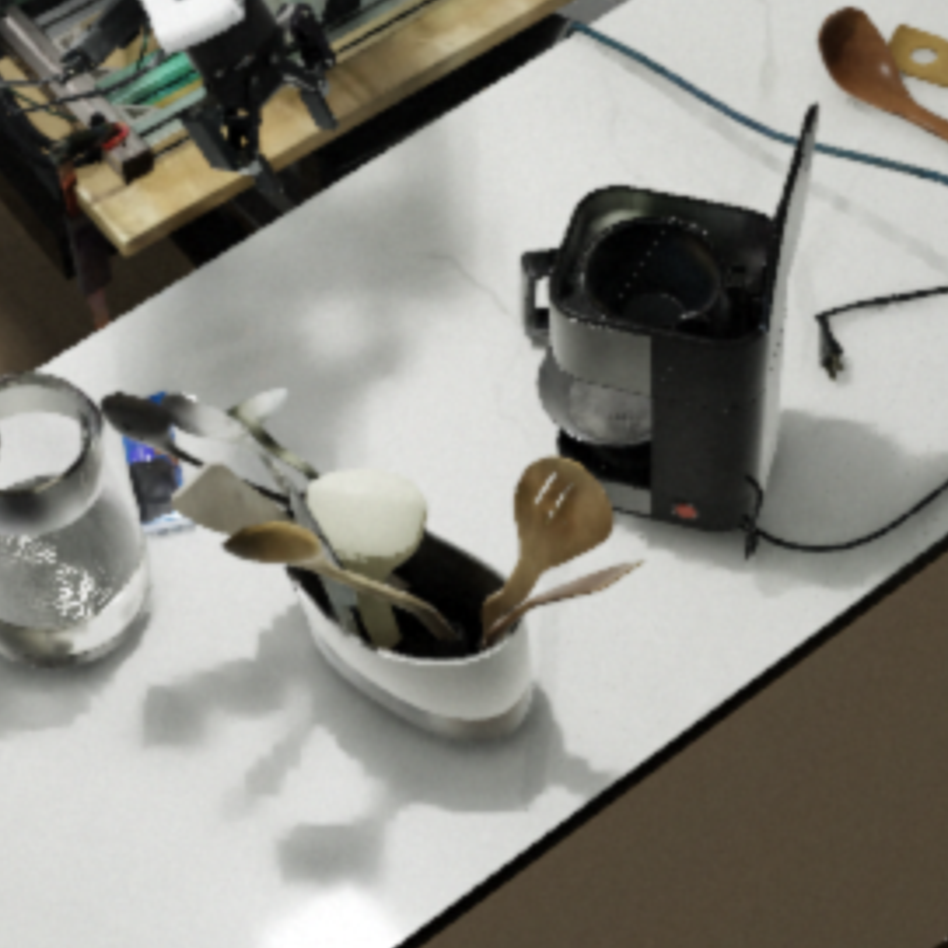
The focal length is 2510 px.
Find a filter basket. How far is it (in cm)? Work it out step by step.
Position in the image: (610, 257)
Edges: (578, 274), (724, 274)
Size in the image = 724 - 578 = 146 px
Actual size ≈ 11.5 cm
Depth = focal length × actual size / size in the image = 2510 × 11.5 / 146 = 197.7 cm
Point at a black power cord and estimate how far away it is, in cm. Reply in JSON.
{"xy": [827, 358], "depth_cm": 214.6}
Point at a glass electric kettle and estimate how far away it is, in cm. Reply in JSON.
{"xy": [29, 456], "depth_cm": 208.1}
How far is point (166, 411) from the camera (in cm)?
183.6
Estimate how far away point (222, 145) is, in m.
1.912
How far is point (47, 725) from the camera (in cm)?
202.9
